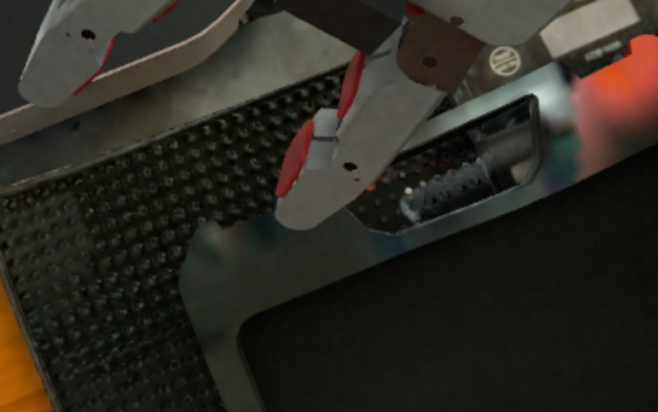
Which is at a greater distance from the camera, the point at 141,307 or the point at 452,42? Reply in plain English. I think the point at 141,307.
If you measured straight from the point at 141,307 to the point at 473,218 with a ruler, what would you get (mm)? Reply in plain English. Roughly 190mm in a straight line.
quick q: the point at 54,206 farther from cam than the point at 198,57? no
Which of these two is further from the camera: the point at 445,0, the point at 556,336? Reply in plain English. Looks like the point at 556,336.
